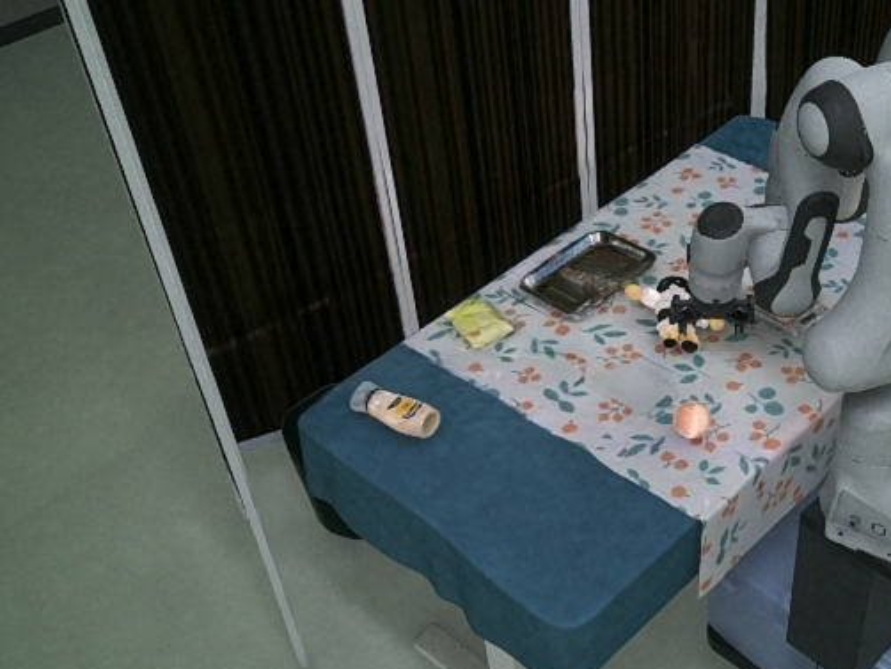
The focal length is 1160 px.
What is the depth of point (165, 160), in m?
2.273
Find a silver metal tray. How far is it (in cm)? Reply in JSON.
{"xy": [602, 277], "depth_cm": 231.8}
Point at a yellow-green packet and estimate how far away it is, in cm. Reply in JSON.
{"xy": [483, 318], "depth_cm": 222.0}
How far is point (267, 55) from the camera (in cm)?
224.3
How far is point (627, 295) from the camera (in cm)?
218.2
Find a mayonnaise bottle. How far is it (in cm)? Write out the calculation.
Location: (378, 407)
Edges: (353, 394), (437, 427)
Size in pixels = √((437 - 353)² + (427 - 394)²) = 90 px
True size ≈ 16.1 cm
Depth = focal length · true size / size in pixels = 1160 · 16.1 / 90 = 207.5 cm
